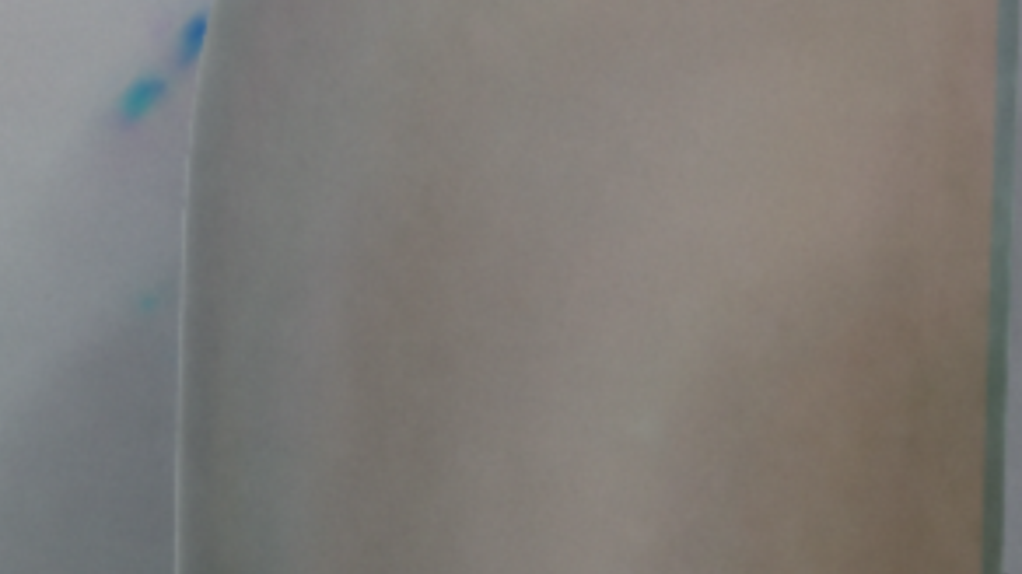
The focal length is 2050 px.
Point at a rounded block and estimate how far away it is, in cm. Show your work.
Location: (586, 369)
Opposite edges: (182, 217), (1015, 217)
Apparent span = 1015 - 182 = 833 px
Real span: about 3.5 cm
Depth = focal length * real span / apparent span = 2050 * 3.5 / 833 = 8.6 cm
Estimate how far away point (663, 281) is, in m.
0.082
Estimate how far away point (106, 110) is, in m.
0.164
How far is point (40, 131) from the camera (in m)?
0.164
